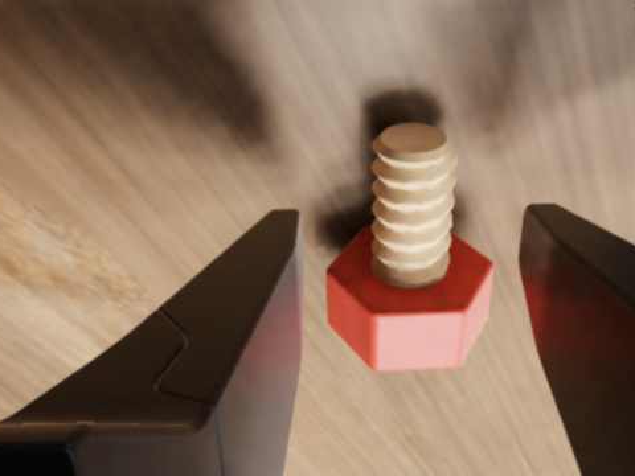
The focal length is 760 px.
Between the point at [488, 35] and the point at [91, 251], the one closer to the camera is the point at [488, 35].
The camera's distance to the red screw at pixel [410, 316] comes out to 0.11 metres.
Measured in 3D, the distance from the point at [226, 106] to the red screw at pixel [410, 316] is 0.04 metres.
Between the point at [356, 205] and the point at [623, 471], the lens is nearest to the point at [623, 471].
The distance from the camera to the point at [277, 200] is 0.13 metres.
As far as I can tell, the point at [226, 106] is 0.11 metres from the camera.
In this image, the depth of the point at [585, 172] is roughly 0.12 metres.
